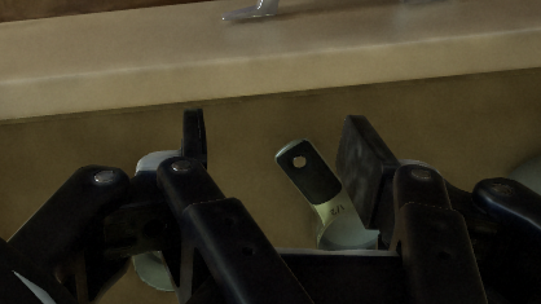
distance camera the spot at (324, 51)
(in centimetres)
22.0cm.
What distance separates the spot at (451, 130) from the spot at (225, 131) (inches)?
6.2in.
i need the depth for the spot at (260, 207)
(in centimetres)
37.2cm.
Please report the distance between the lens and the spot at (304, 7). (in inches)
11.4in.
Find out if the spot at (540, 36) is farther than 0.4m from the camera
No.
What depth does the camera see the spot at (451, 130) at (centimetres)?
35.9cm.
